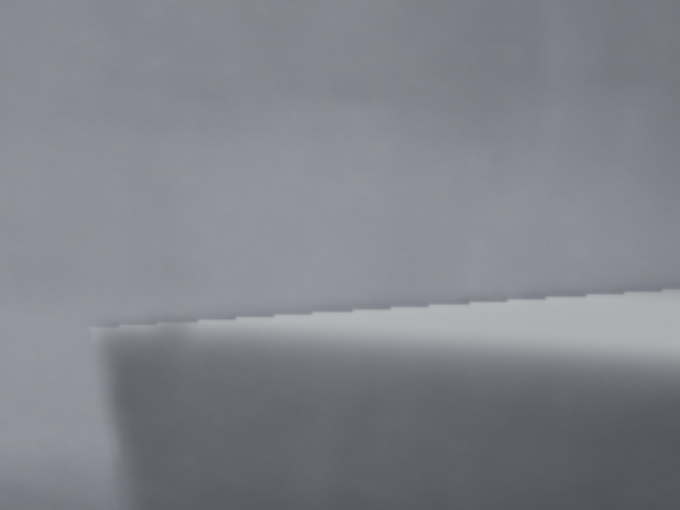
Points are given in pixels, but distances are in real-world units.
Input: distance the point at x=49, y=389 and the point at x=376, y=216
Tell me briefly.
Output: That's roughly 0.033 meters.
Input: Let me check the distance from the point at x=374, y=214 to the point at x=633, y=92. Tell me briefly.
Output: Close to 0.023 meters.
Input: What's the camera depth reading for the point at x=376, y=216? Tell me briefly.
Output: Estimated at 0.127 meters.
Input: For this image, determine the depth of the point at x=374, y=214. Tell me briefly.
Output: The camera is 0.127 meters from the point at x=374, y=214.
Input: What depth does the camera see the point at x=412, y=57 at? Tell me briefly.
Output: Roughly 0.121 meters.
Input: From this vantage point, how far off is the point at x=49, y=389? Tell me briefly.
Output: Close to 0.136 meters.
